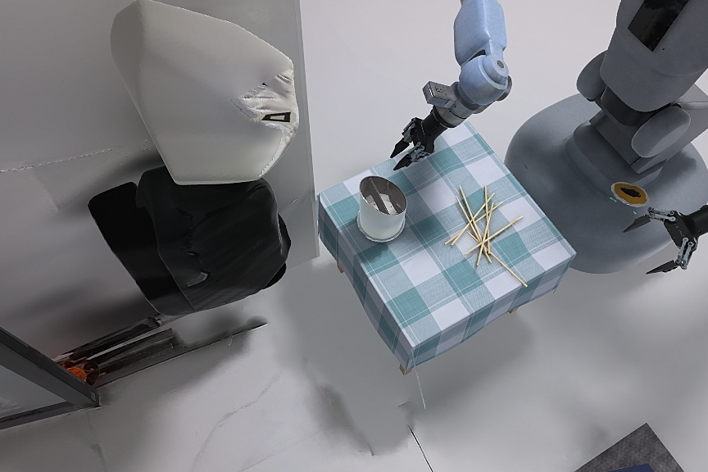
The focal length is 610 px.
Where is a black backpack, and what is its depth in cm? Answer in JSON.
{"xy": [247, 230], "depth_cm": 133.7}
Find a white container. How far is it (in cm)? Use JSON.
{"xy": [384, 199], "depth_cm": 155.4}
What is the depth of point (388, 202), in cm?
155.9
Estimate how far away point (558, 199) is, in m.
1.794
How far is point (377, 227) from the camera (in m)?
1.459
